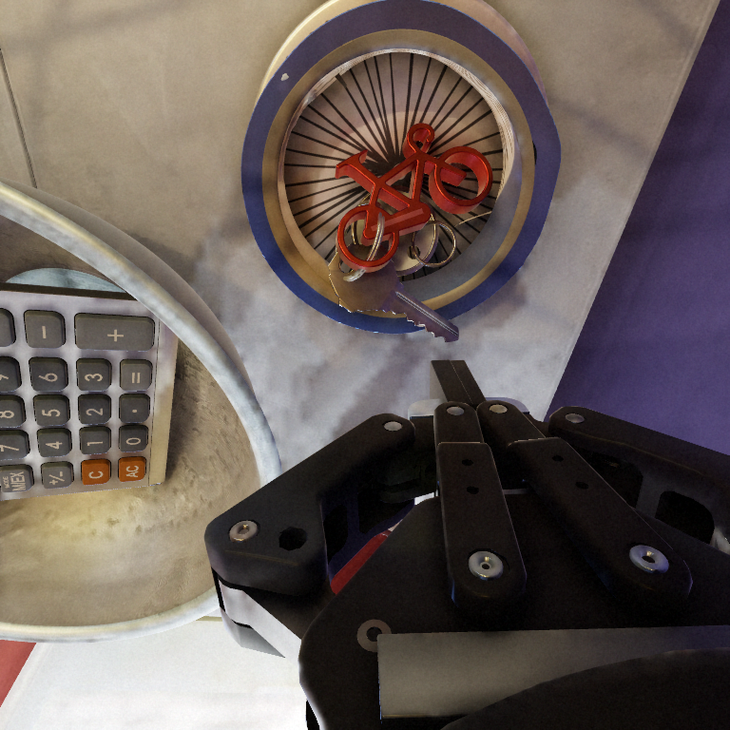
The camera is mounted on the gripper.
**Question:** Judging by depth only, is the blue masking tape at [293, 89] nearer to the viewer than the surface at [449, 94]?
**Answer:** Yes

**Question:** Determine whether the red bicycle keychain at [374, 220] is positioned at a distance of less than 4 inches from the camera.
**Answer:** No

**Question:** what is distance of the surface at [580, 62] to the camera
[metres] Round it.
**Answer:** ~0.15 metres

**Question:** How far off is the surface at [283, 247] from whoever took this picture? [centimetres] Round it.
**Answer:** ~15 centimetres

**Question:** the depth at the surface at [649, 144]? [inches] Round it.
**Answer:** ~6 inches

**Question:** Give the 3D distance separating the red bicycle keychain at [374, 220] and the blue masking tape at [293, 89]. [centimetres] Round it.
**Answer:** ~4 centimetres

